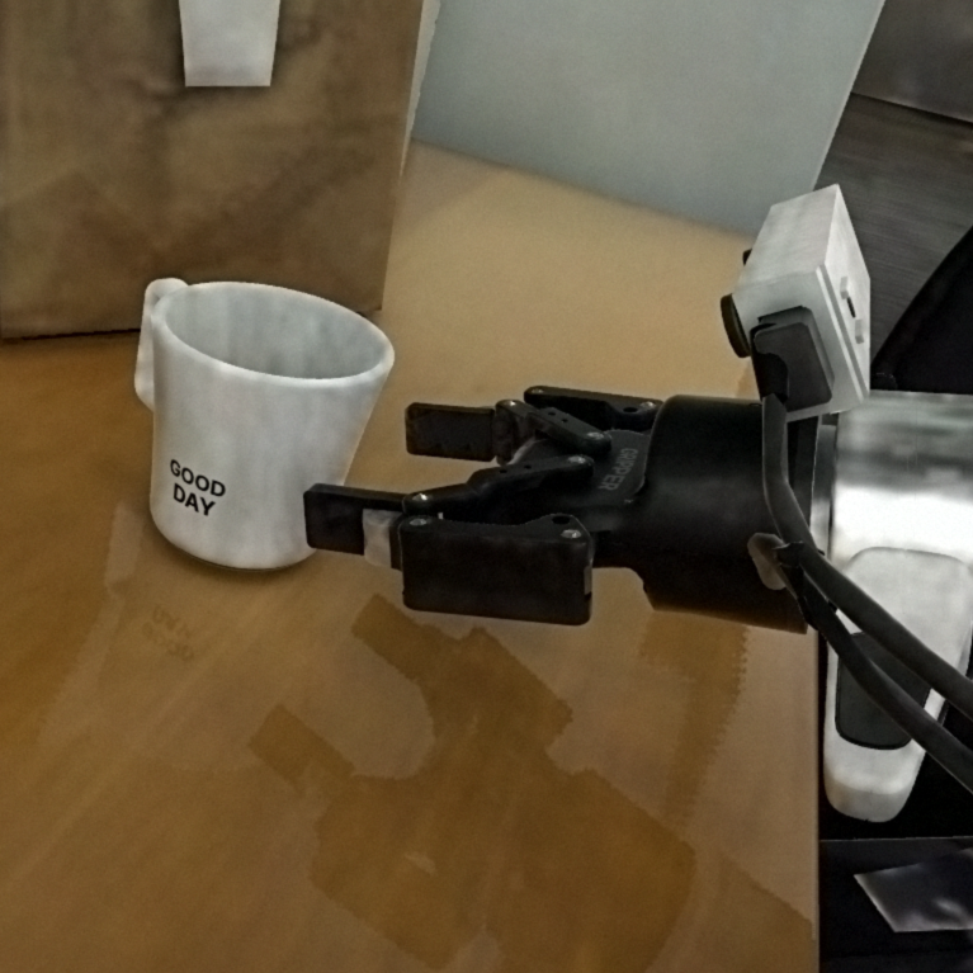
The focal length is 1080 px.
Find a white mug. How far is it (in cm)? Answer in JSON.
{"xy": [248, 459], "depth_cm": 39.8}
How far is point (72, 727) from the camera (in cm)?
33.5
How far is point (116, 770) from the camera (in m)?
0.32
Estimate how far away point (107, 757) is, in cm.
32.6
